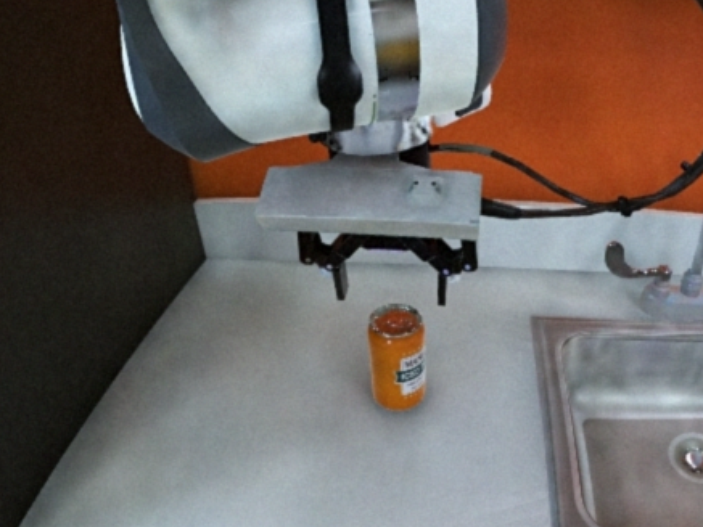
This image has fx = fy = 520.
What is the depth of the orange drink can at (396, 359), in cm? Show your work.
Real span ≈ 11.3 cm
Edges: (396, 304), (396, 410)
Span in pixels = 410 - 304 = 106 px
Distance = focal length × real span / span in pixels = 520 × 11.3 / 106 = 55.4 cm
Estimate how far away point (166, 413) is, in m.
0.551
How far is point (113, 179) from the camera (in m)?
0.579
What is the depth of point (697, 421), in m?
0.640
